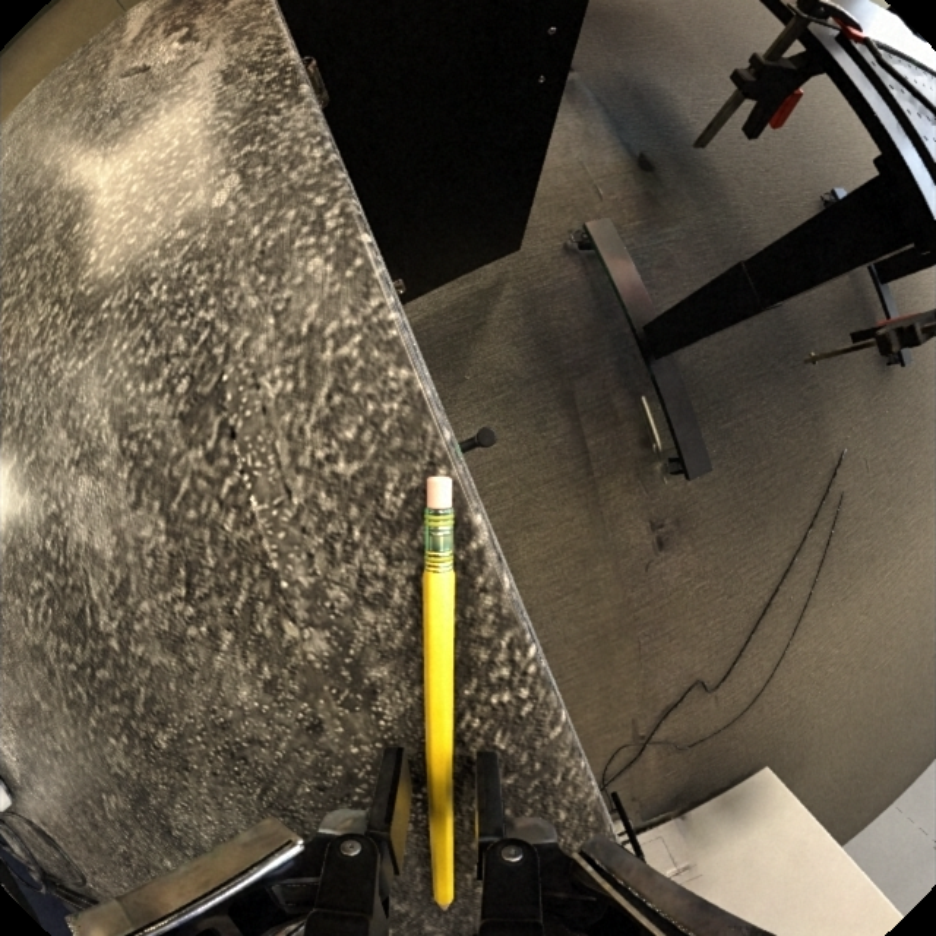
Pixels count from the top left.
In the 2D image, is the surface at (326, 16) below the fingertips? No
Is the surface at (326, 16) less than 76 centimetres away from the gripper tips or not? Yes
